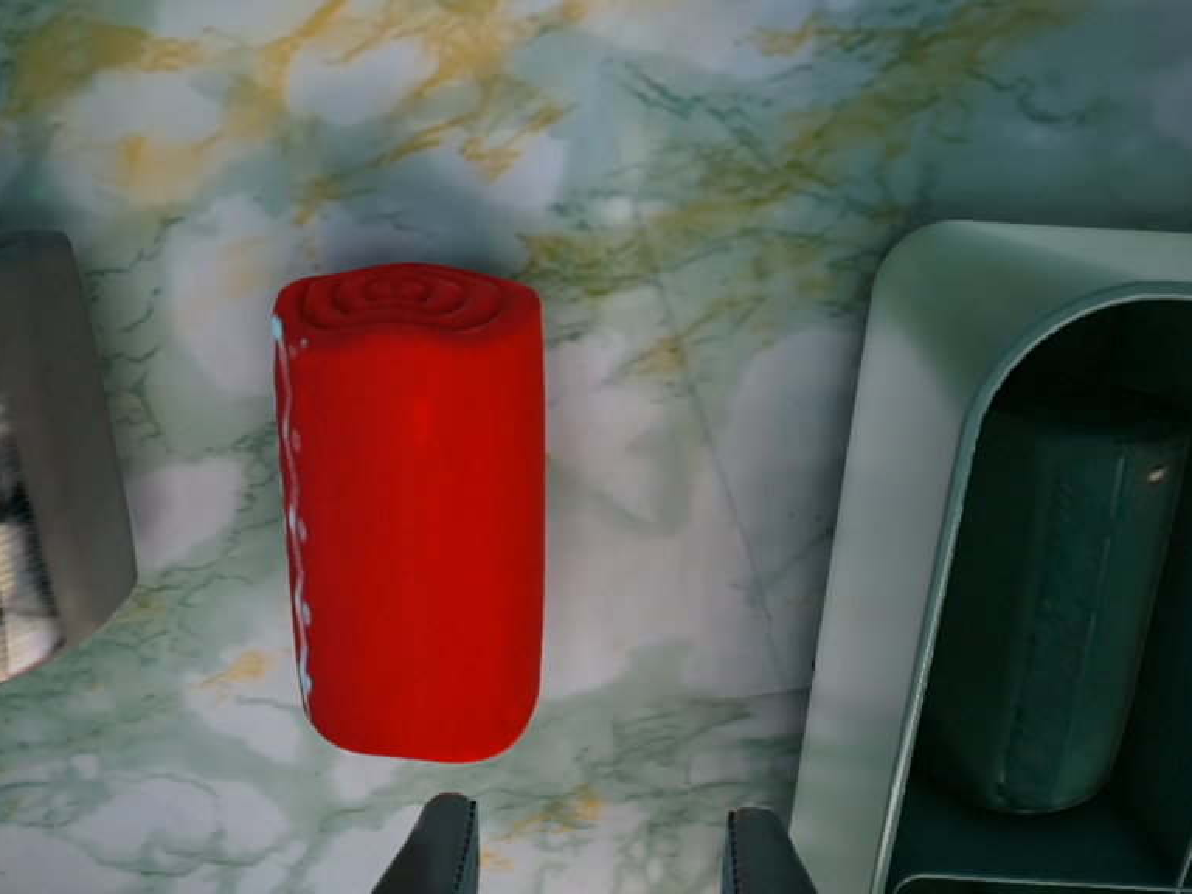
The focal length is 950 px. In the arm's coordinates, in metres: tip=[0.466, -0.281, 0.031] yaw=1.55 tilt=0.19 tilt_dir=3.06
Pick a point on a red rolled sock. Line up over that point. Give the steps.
Red rolled sock: at (393, 556)
Going straight down, the gripper lands at: (611, 421)
Offset right in the image ≈ -0.039 m
Offset up in the image ≈ -0.008 m
Image right, in the arm's axes = (cos(yaw), sin(yaw)) = (cos(1.55), sin(1.55)) = (0.021, 1.000)
Image up, in the arm's axes = (-sin(yaw), cos(yaw)) = (-1.000, 0.021)
Move = offset right · image right + offset up · image up = -0.039 · (0.021, 1.000) + (-0.008) · (-1.000, 0.021) = (0.007, -0.039) m
Goal = tip + move = (0.466, -0.281) + (0.007, -0.039) = (0.473, -0.320) m
Length of the move = √(0.007² + (-0.039)²) = 0.040 m
Lined up before the move (within 0.02 m)? 0.040 ≥ 0.02, so no
